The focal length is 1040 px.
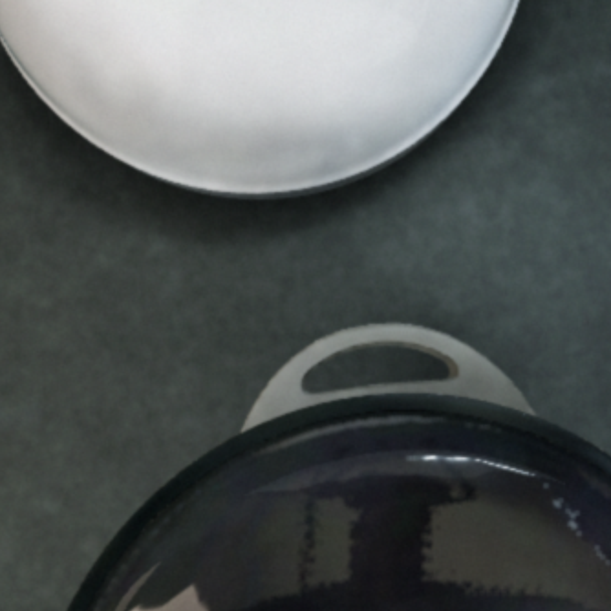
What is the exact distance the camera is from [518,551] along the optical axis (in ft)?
0.495

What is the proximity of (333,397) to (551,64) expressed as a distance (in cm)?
10.5

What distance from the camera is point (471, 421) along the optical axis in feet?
0.522

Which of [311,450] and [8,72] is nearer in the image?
[311,450]

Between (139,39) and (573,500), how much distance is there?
0.113 m

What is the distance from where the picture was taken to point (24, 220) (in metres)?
0.249

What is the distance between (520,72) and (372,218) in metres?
0.049

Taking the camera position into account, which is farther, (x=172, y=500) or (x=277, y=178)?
(x=277, y=178)

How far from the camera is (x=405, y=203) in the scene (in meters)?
0.243

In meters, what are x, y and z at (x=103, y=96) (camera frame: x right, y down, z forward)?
(-0.039, -0.041, 0.210)

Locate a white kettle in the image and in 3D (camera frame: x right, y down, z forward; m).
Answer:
[156,74], at (-0.028, -0.043, 0.200)

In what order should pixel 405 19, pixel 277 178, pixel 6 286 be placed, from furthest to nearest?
1. pixel 6 286
2. pixel 277 178
3. pixel 405 19

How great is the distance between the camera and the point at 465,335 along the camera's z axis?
0.238m

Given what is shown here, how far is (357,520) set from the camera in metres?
0.153

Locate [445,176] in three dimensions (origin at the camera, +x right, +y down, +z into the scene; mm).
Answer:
(33, -30, 243)

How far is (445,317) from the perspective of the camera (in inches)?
9.41

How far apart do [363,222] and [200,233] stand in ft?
0.124

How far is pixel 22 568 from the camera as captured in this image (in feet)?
0.783
